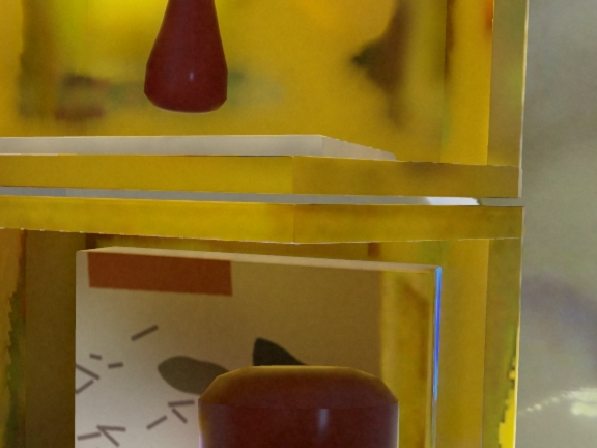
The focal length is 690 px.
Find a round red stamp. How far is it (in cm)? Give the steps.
Pixel: (185, 56)
Edges: (149, 57), (224, 57)
Size in pixels = 224 - 149 = 75 px
Physical size ≈ 2.3 cm
Distance from the camera = focal length · physical size / size in pixels = 690 · 2.3 / 75 = 21.2 cm
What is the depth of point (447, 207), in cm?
14.0
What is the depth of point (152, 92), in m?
0.214
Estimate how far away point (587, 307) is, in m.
0.195
